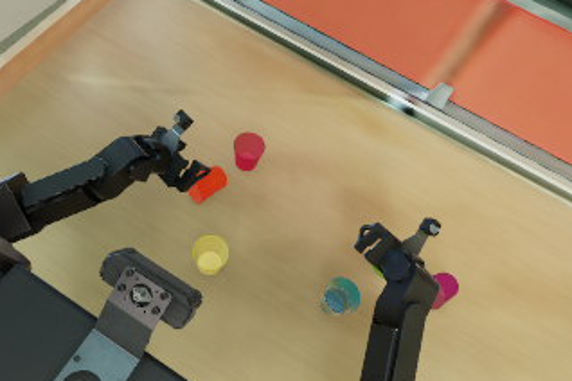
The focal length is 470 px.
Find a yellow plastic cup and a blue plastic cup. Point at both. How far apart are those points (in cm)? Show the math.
Yellow plastic cup: at (214, 256), depth ≈ 106.9 cm
Blue plastic cup: at (346, 292), depth ≈ 102.3 cm
Difference in the image plane ≈ 30.0 cm
Depth difference = 106.9 − 102.3 = 4.6 cm
Total distance = √(difference in the image plane² + depth difference²) = √(30.0² + 4.6²) = 30.4 cm
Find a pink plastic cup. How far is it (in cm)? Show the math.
Position in the image: (247, 155)
Opposite edges: (250, 132), (250, 170)
Span in the image = 170 − 132 = 38 px
Physical span ≈ 9.3 cm
Distance = focal length × physical span / span in the image = 470 × 9.3 / 38 = 115.0 cm
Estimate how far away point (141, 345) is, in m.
0.417
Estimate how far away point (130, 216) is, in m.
1.090
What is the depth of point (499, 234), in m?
1.171
